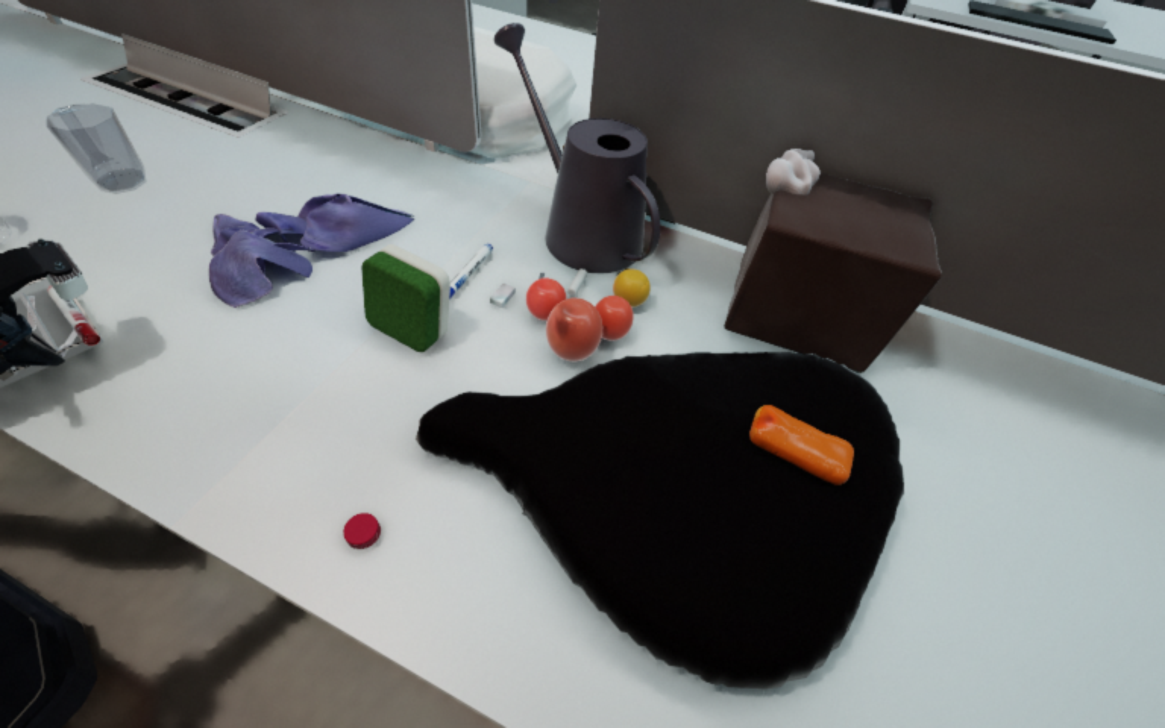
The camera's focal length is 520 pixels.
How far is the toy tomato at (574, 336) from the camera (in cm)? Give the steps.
Physical span ≈ 7.6 cm
Endpoints: (574, 297), (574, 360)
Span in pixels = 360 - 297 = 63 px
Distance from the camera = focal length * physical span / span in pixels = 520 * 7.6 / 63 = 62.7 cm
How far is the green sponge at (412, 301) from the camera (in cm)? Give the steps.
Physical span ≈ 11.1 cm
Endpoints: (362, 276), (448, 319)
Span in pixels = sqrt((448 - 362)^2 + (319 - 276)^2) = 96 px
Distance from the camera = focal length * physical span / span in pixels = 520 * 11.1 / 96 = 60.1 cm
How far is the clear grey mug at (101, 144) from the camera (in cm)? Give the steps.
Physical span ≈ 8.1 cm
Endpoints: (77, 164), (122, 128)
Span in pixels = sqrt((122 - 77)^2 + (164 - 128)^2) = 58 px
Distance from the camera = focal length * physical span / span in pixels = 520 * 8.1 / 58 = 72.6 cm
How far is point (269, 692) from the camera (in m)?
1.017
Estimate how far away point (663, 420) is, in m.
0.526
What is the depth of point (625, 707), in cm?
42.1
